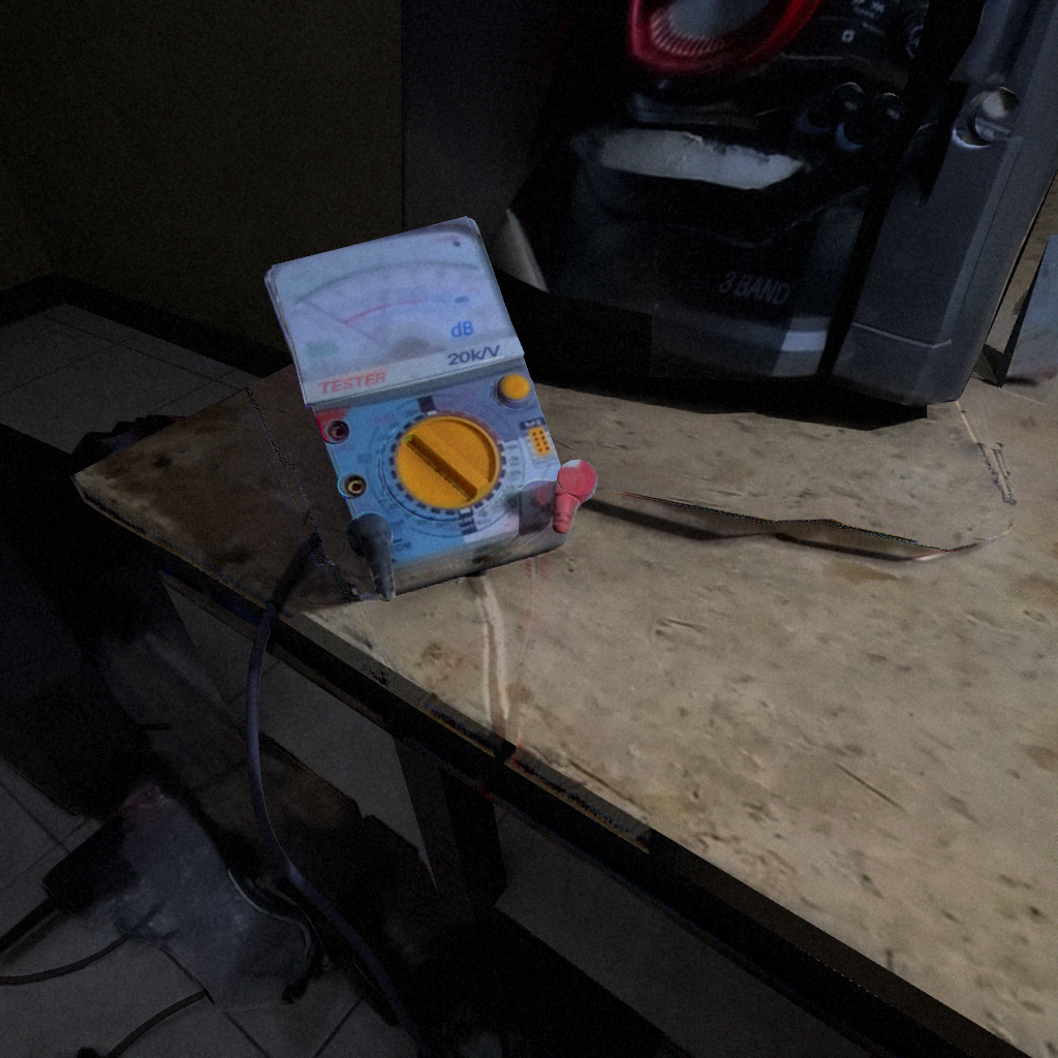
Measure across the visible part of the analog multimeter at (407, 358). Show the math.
Actual size ≈ 14.1 cm
Edge pixels: (369, 240), (476, 570)
Apparent size = √((476 − 369)² + (570 − 240)²) = 347 px
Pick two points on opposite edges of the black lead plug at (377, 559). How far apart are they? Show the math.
Actual size ≈ 3.2 cm
Edge pixels: (362, 512), (391, 600)
Apparent size = √((391 − 362)² + (600 − 512)²) = 93 px
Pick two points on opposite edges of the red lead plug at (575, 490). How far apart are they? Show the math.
Actual size ≈ 2.4 cm
Edge pixels: (571, 526), (579, 460)
Apparent size = √((579 − 571)² + (526 − 460)²) = 66 px
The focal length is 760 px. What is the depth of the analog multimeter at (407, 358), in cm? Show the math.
Distance from the camera = focal length × actual size / apparent size = 760 × 14.1 / 347 = 30.9 cm
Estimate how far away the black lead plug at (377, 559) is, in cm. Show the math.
Distance from the camera = focal length × actual size / apparent size = 760 × 3.2 / 93 = 26.2 cm
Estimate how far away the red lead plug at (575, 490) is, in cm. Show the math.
Distance from the camera = focal length × actual size / apparent size = 760 × 2.4 / 66 = 27.6 cm
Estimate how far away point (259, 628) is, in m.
0.293
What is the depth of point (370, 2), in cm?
106.8
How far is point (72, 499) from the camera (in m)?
0.675
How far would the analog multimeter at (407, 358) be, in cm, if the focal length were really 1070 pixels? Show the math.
Distance from the camera = focal length × actual size / apparent size = 1070 × 14.1 / 347 = 43.5 cm
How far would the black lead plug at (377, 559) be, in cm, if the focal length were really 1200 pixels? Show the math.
Distance from the camera = focal length × actual size / apparent size = 1200 × 3.2 / 93 = 41.3 cm
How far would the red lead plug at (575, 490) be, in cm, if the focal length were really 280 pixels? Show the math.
Distance from the camera = focal length × actual size / apparent size = 280 × 2.4 / 66 = 10.2 cm
